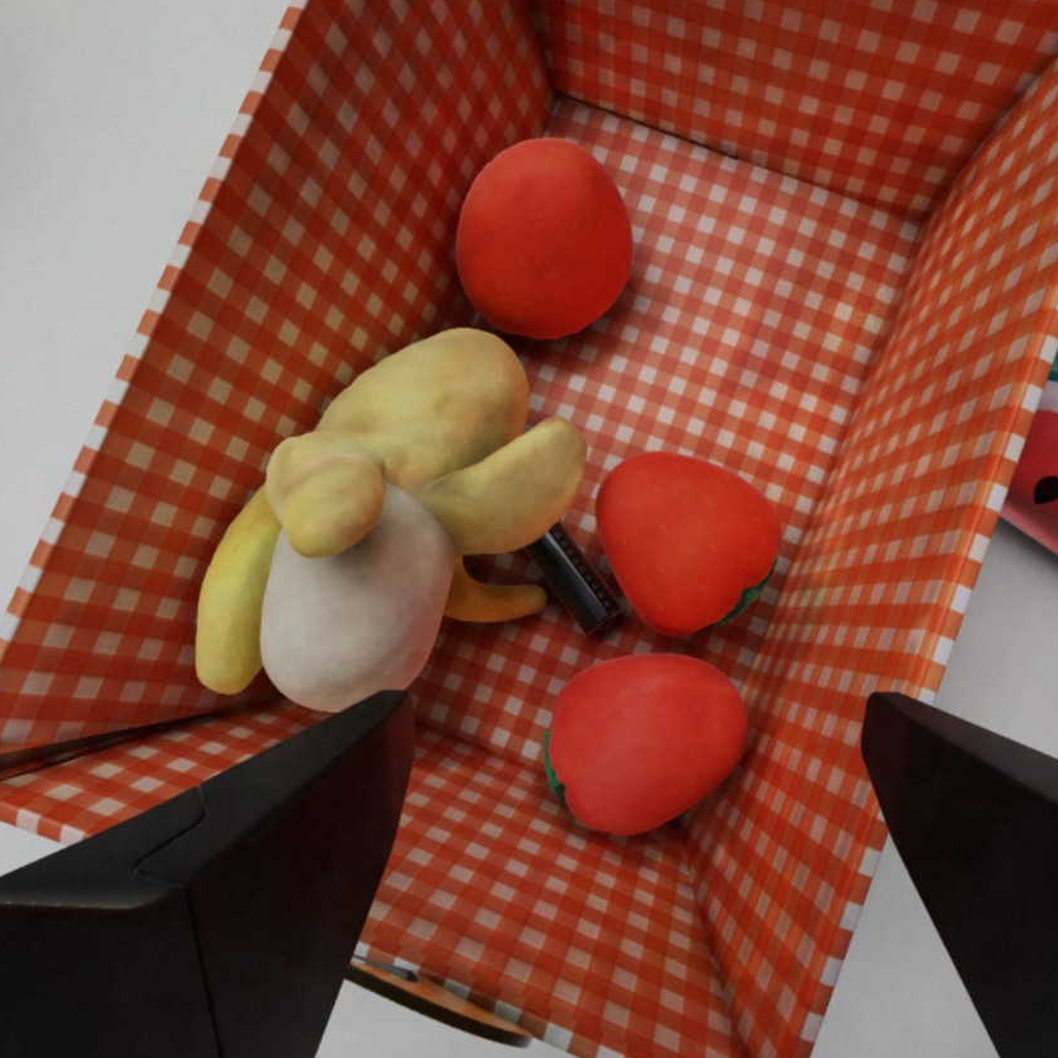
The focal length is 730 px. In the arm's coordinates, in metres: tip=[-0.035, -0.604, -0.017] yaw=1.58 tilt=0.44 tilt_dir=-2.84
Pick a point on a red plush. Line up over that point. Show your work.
Red plush: pixel (620, 736)
Spot straight below the gripper: (658, 693)
Error right in the picture ≈ -0.009 m
Error up in the picture ≈ -0.011 m
Picture right, in the arm's axes = (cos(yaw), sin(yaw)) = (cos(1.58), sin(1.58)) = (-0.009, 1.000)
Picture up, in the arm's axes = (-sin(yaw), cos(yaw)) = (-1.000, -0.009)
Move = error right × picture right + error up × picture up = -0.009 × (-0.009, 1.000) + (-0.011) × (-1.000, -0.009) = (0.011, -0.009) m
New position = tip + move = (-0.035, -0.604) + (0.011, -0.009) = (-0.024, -0.613) m
Length of the move = √(0.011² + (-0.009)²) = 0.014 m
Already lined up (within 0.02 m)? 0.014 < 0.02, so yes
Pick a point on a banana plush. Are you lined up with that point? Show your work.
Banana plush: pixel (363, 526)
Spot straight below the gripper: (658, 693)
Error right in the picture ≈ -0.052 m
Error up in the picture ≈ 0.033 m
Picture right, in the arm's axes = (cos(yaw), sin(yaw)) = (cos(1.58), sin(1.58)) = (-0.009, 1.000)
Picture up, in the arm's axes = (-sin(yaw), cos(yaw)) = (-1.000, -0.009)
Move = error right × picture right + error up × picture up = -0.052 × (-0.009, 1.000) + 0.033 × (-1.000, -0.009) = (-0.033, -0.052) m
New position = tip + move = (-0.035, -0.604) + (-0.033, -0.052) = (-0.068, -0.656) m
Length of the move = √((-0.033)² + (-0.052)²) = 0.062 m
Lined up (within 0.02 m)? 0.062 ≥ 0.02, so no
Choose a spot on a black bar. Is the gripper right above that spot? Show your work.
Black bar: pixel (562, 563)
Spot straight below the gripper: (658, 693)
Error right in the picture ≈ -0.031 m
Error up in the picture ≈ 0.037 m
Picture right, in the arm's axes = (cos(yaw), sin(yaw)) = (cos(1.58), sin(1.58)) = (-0.009, 1.000)
Picture up, in the arm's axes = (-sin(yaw), cos(yaw)) = (-1.000, -0.009)
Move = error right × picture right + error up × picture up = -0.031 × (-0.009, 1.000) + 0.037 × (-1.000, -0.009) = (-0.037, -0.031) m
New position = tip + move = (-0.035, -0.604) + (-0.037, -0.031) = (-0.072, -0.635) m
Length of the move = √((-0.037)² + (-0.031)²) = 0.048 m
Lined up (within 0.02 m)? 0.048 ≥ 0.02, so no
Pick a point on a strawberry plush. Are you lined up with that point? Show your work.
Strawberry plush: pixel (695, 531)
Spot straight below the gripper: (658, 693)
Error right in the picture ≈ 0.009 m
Error up in the picture ≈ 0.041 m
Picture right, in the arm's axes = (cos(yaw), sin(yaw)) = (cos(1.58), sin(1.58)) = (-0.009, 1.000)
Picture up, in the arm's axes = (-sin(yaw), cos(yaw)) = (-1.000, -0.009)
Move = error right × picture right + error up × picture up = 0.009 × (-0.009, 1.000) + 0.041 × (-1.000, -0.009) = (-0.041, 0.009) m
New position = tip + move = (-0.035, -0.604) + (-0.041, 0.009) = (-0.076, -0.595) m
Length of the move = √((-0.041)² + 0.009²) = 0.042 m
Lined up (within 0.02 m)? 0.042 ≥ 0.02, so no
